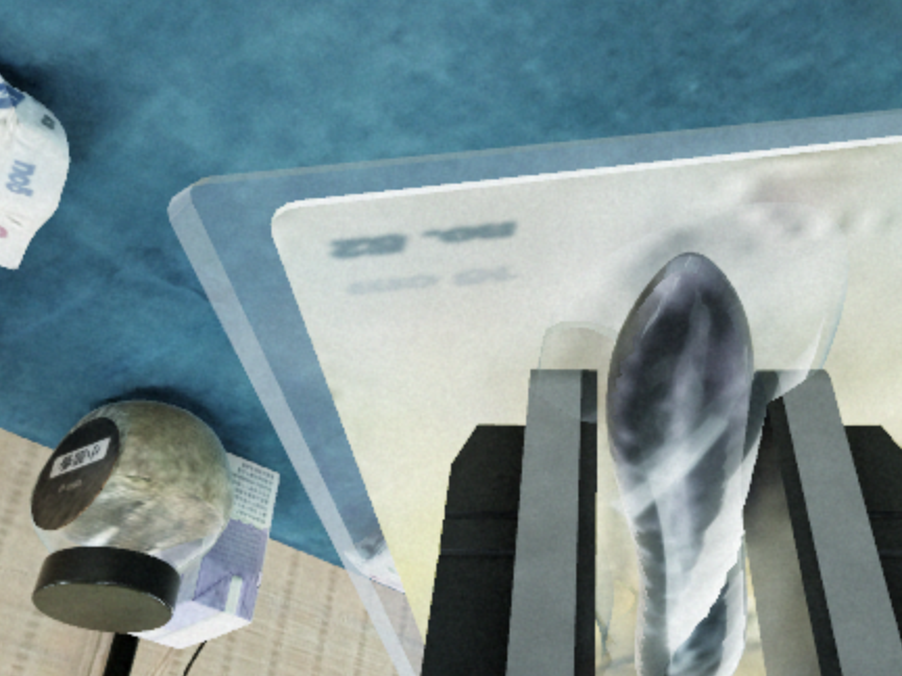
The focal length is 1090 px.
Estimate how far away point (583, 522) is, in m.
0.092
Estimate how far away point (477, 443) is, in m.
0.104
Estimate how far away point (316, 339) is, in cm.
10.5
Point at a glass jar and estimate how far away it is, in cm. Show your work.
Position in the image: (130, 457)
Edge pixels: (44, 467), (233, 497)
Apparent span = √((233 - 44)² + (497 - 467)²) = 191 px
True span ≈ 9.6 cm
Depth = focal length · true span / apparent span = 1090 · 9.6 / 191 = 54.8 cm
